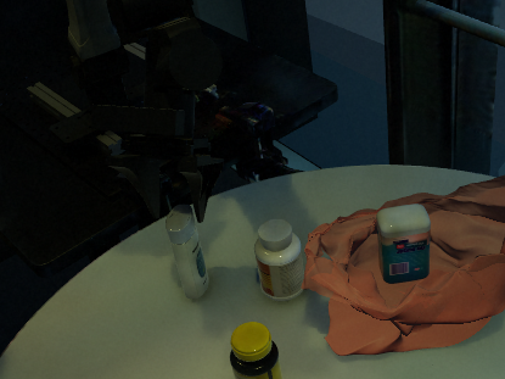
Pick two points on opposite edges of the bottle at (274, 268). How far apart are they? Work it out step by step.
Physical size ≈ 5.4 cm
Opposite edges: (258, 271), (302, 265)
Apparent size = sqrt((302 - 258)^2 + (271 - 265)^2) = 44 px
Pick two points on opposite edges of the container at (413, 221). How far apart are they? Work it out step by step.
Physical size ≈ 6.0 cm
Opposite edges: (378, 245), (429, 242)
Apparent size = sqrt((429 - 378)^2 + (245 - 242)^2) = 51 px
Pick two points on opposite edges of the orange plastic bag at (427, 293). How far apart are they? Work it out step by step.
Physical size ≈ 18.3 cm
Opposite edges: (408, 196), (439, 347)
Apparent size = sqrt((439 - 408)^2 + (347 - 196)^2) = 154 px
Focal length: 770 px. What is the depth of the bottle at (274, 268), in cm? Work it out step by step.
Depth = focal length * physical size / apparent size = 770 * 5.4 / 44 = 94.5 cm
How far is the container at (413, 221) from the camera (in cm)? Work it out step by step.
Depth = focal length * physical size / apparent size = 770 * 6.0 / 51 = 90.6 cm
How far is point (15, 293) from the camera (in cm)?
255.4
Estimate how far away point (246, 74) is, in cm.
142.0
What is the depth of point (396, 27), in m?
1.856
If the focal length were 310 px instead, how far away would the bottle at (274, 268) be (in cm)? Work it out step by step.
Depth = focal length * physical size / apparent size = 310 * 5.4 / 44 = 38.0 cm
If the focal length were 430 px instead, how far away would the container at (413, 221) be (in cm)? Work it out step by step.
Depth = focal length * physical size / apparent size = 430 * 6.0 / 51 = 50.6 cm
